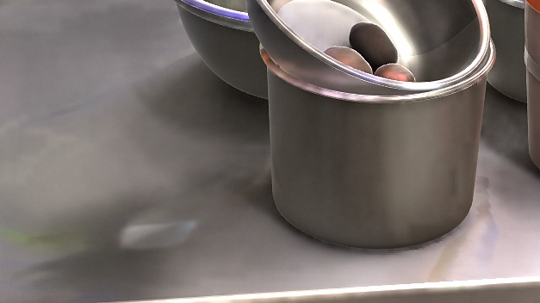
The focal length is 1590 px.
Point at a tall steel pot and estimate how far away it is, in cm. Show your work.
Location: (351, 139)
Edge pixels: (270, 147), (479, 142)
Size in the image = √((479 − 270)² + (147 − 142)²) = 209 px
Real size ≈ 13.6 cm
Distance = focal length × real size / size in the image = 1590 × 13.6 / 209 = 103.5 cm
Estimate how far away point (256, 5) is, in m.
0.982
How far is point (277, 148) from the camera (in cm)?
103.3
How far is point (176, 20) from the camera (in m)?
1.343
